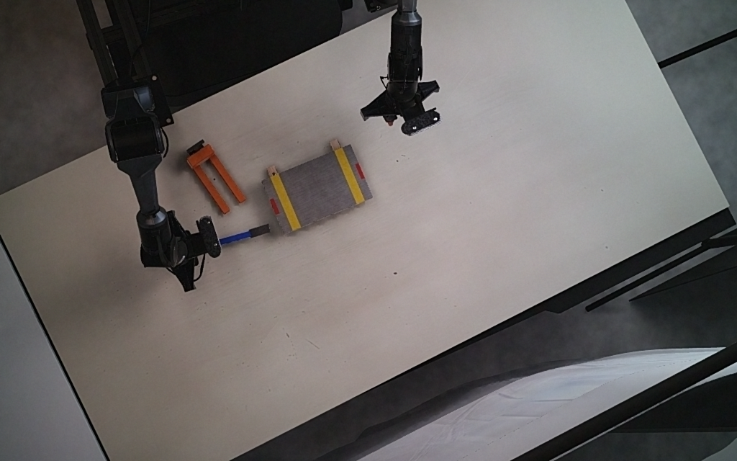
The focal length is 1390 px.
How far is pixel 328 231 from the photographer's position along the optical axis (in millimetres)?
2921

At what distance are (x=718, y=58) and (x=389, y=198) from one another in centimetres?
134.0

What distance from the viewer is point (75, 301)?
285.5 centimetres

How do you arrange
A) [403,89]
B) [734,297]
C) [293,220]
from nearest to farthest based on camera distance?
[403,89] → [293,220] → [734,297]

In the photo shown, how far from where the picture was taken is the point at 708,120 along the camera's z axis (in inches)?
150.00

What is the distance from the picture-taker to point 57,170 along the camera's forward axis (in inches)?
113.23

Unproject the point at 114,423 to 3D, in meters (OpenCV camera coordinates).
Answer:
(-0.519, 0.392, 2.839)

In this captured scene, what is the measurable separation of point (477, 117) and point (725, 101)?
1133mm

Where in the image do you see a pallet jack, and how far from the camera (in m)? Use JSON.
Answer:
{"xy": [199, 155], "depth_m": 2.870}

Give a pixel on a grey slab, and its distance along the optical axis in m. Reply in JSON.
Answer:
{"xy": [321, 181], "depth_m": 2.888}

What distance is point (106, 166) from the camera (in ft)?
9.472

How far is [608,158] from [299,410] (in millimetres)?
851

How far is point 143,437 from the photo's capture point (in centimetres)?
284.3

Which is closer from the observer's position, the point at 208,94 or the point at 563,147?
the point at 563,147

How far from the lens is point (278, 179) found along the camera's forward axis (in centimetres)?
288.0

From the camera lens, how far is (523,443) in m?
1.954

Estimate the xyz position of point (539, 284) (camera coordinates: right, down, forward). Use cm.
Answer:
(36.3, 11.4, 295.5)

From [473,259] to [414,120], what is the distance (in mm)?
396

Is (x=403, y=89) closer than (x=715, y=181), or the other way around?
(x=403, y=89)
